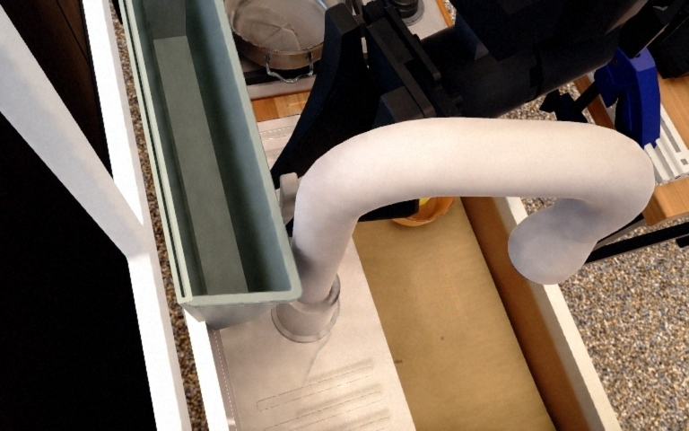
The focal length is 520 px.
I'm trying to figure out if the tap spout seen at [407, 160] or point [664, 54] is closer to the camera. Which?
the tap spout seen at [407, 160]
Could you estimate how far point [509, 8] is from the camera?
182 mm
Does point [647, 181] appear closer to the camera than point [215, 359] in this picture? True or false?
true
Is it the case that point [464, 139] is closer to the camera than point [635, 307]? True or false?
true
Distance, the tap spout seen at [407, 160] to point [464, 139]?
18 mm
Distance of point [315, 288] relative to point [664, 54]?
439 mm
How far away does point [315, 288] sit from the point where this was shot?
272 mm
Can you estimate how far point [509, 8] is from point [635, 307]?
991 mm
